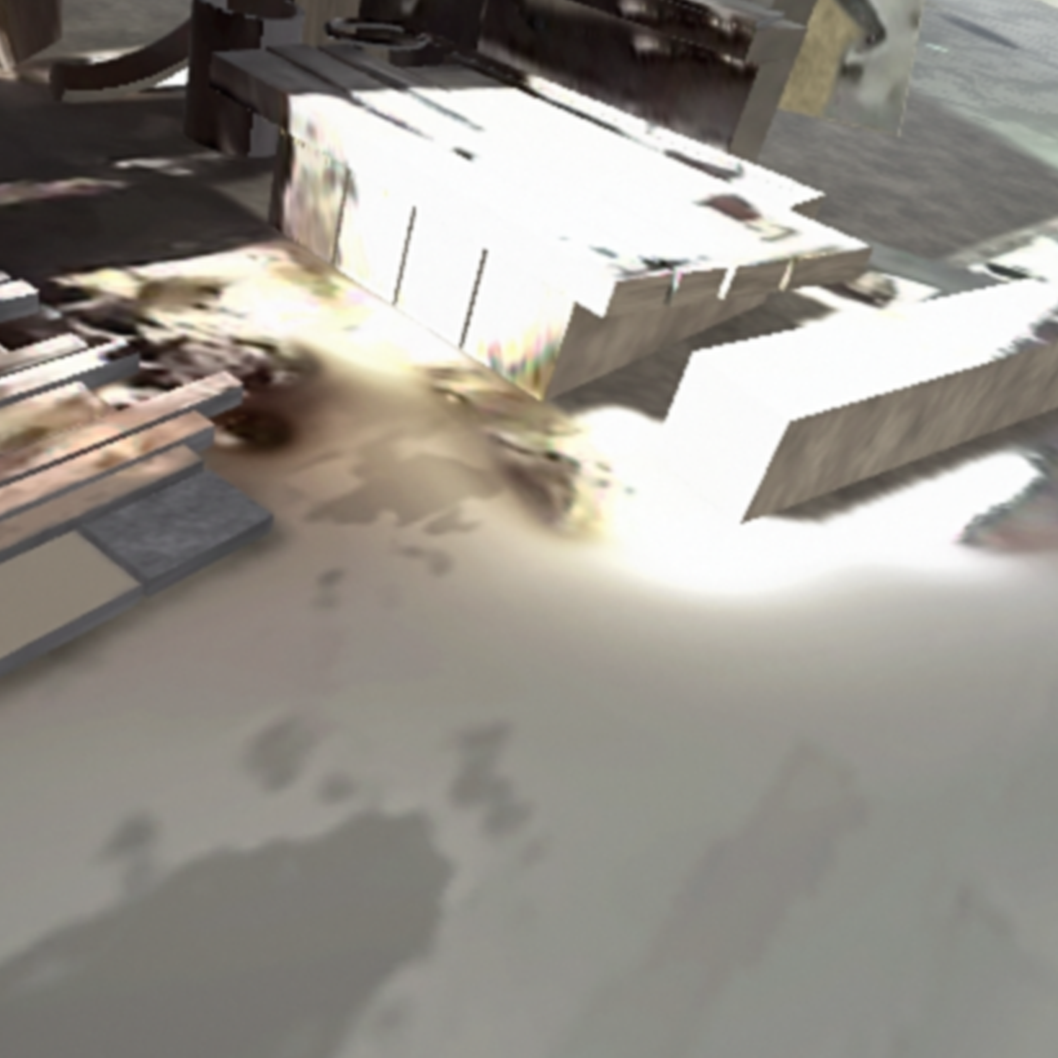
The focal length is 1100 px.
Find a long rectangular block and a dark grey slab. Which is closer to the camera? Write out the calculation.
Long rectangular block: pixel (775, 442), depth ≈ 60.7 cm
Dark grey slab: pixel (197, 525), depth ≈ 51.8 cm
Comparison: 51.8 < 60.7
Closer to the camera: dark grey slab
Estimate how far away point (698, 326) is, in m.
0.829
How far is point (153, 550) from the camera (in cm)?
49.8
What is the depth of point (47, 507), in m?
0.501
